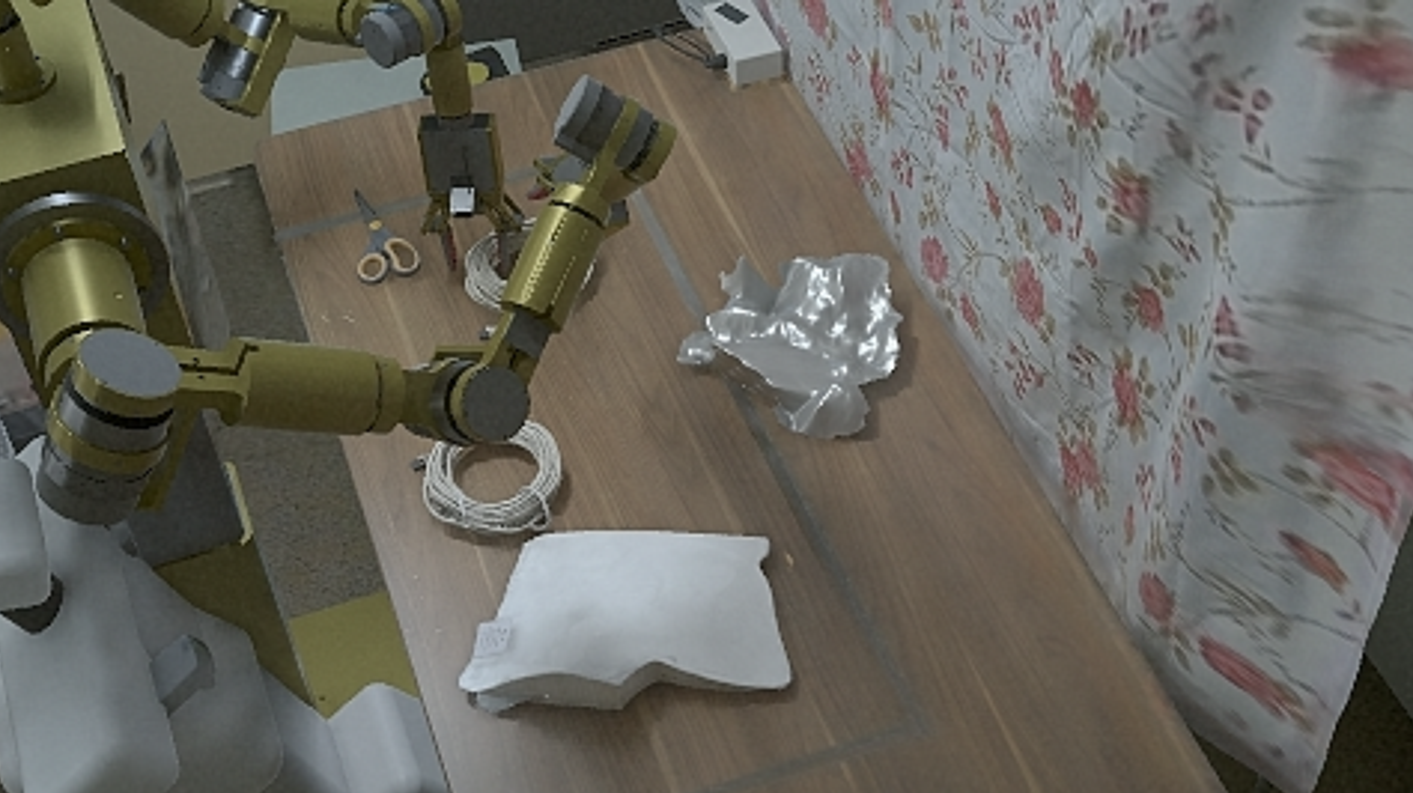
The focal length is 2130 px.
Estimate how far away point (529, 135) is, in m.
2.91
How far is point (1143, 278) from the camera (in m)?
2.11
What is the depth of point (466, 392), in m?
1.98
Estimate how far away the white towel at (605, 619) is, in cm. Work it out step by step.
True size: about 30.8 cm
Edges: (492, 622), (774, 615)
Apparent size = sqrt((774 - 492)^2 + (622 - 615)^2) = 282 px
Distance from the camera = focal length * true size / apparent size = 2130 * 30.8 / 282 = 232.6 cm
